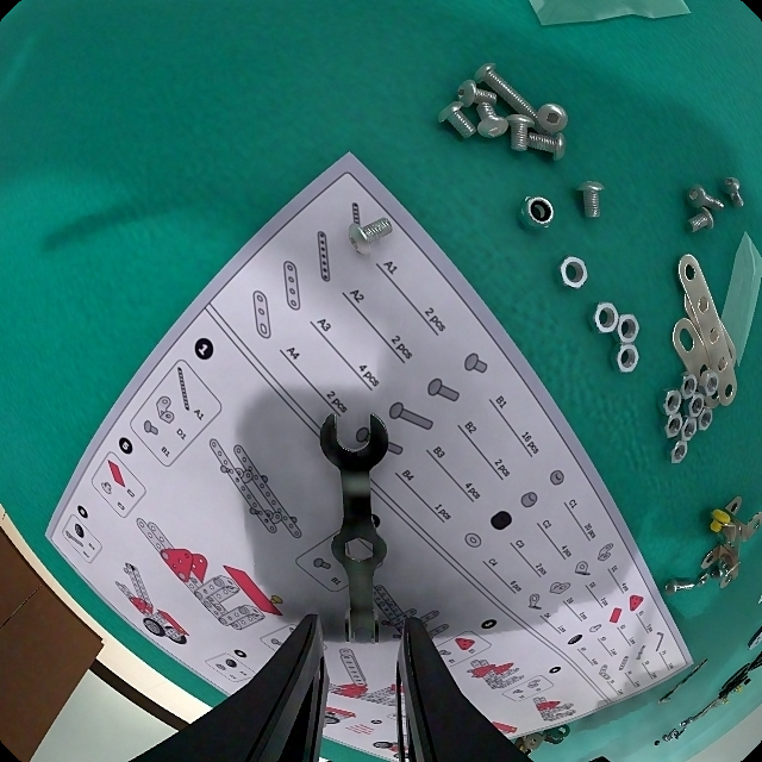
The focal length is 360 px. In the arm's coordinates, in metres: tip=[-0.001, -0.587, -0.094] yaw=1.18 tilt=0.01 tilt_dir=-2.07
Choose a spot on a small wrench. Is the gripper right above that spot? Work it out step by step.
Small wrench: at (355, 523)
Where the gripper would land: (360, 623)
Offset right in the image ≈ -0.001 m
Offset up in the image ≈ 0.035 m
Image right, in the arm's axes = (cos(yaw), sin(yaw)) = (cos(1.18), sin(1.18)) = (0.381, 0.925)
Image up, in the arm's axes = (-sin(yaw), cos(yaw)) = (-0.925, 0.381)
Move = offset right * image right + offset up * image up = -0.001 * (0.381, 0.925) + 0.035 * (-0.925, 0.381) = (-0.033, 0.012) m
New position = tip + move = (-0.001, -0.587) + (-0.033, 0.012) = (-0.034, -0.575) m
Distance to move = sqrt((-0.033)^2 + 0.012^2) = 0.035 m
Lined up (within 0.02 m)? 0.035 >= 0.02, so no
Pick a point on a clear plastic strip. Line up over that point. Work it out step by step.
Clear plastic strip: at (735, 307)
Where the gripper would land: (360, 623)
Offset right in the image ≈ 0.107 m
Offset up in the image ≈ 0.092 m
Image right, in the arm's axes = (cos(yaw), sin(yaw)) = (cos(1.18), sin(1.18)) = (0.381, 0.925)
Image up, in the arm's axes = (-sin(yaw), cos(yaw)) = (-0.925, 0.381)
Move = offset right * image right + offset up * image up = 0.107 * (0.381, 0.925) + 0.092 * (-0.925, 0.381) = (-0.044, 0.134) m
New position = tip + move = (-0.001, -0.587) + (-0.044, 0.134) = (-0.045, -0.453) m
Distance to move = sqrt((-0.044)^2 + 0.134^2) = 0.141 m
Lined up before the move (within 0.02 m)? 0.141 >= 0.02, so no
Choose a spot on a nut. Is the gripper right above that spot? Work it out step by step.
Nut: at (631, 347)
Where the gripper would land: (360, 623)
Offset right in the image ≈ 0.063 m
Offset up in the image ≈ 0.078 m
Image right, in the arm's axes = (cos(yaw), sin(yaw)) = (cos(1.18), sin(1.18)) = (0.381, 0.925)
Image up, in the arm's axes = (-sin(yaw), cos(yaw)) = (-0.925, 0.381)
Move = offset right * image right + offset up * image up = 0.063 * (0.381, 0.925) + 0.078 * (-0.925, 0.381) = (-0.048, 0.088) m
New position = tip + move = (-0.001, -0.587) + (-0.048, 0.088) = (-0.049, -0.499) m
Distance to move = sqrt((-0.048)^2 + 0.088^2) = 0.100 m
Lined up (within 0.02 m)? 0.100 >= 0.02, so no
